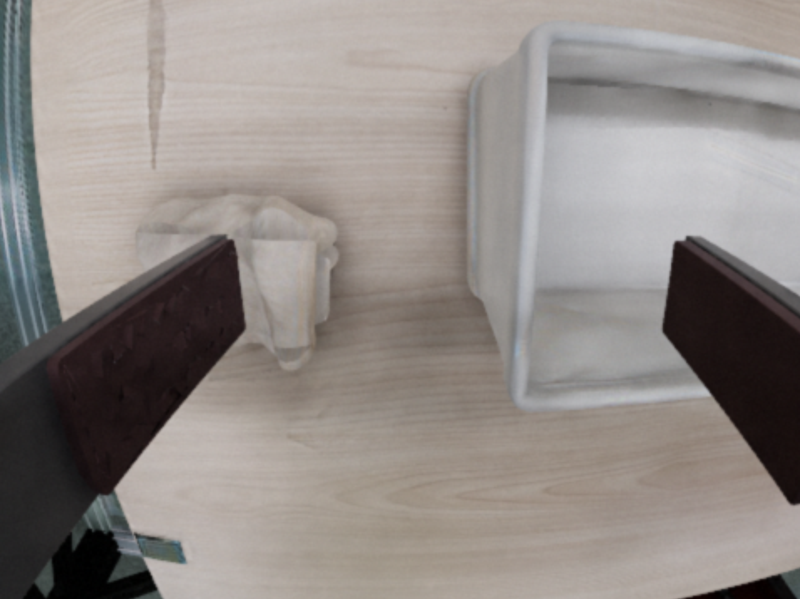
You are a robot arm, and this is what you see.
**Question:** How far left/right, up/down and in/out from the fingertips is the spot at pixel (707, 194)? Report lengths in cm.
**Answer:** right by 11.0 cm, then up by 0.1 cm, then forward by 12.5 cm

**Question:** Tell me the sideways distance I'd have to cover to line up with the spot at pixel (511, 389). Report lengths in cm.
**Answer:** right by 1.5 cm

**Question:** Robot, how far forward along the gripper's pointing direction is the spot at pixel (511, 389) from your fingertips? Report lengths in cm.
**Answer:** roughly 3.3 cm

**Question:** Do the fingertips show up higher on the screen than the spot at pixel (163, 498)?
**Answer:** yes

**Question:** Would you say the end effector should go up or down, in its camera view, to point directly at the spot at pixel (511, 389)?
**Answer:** down

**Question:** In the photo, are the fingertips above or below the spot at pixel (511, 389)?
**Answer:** above

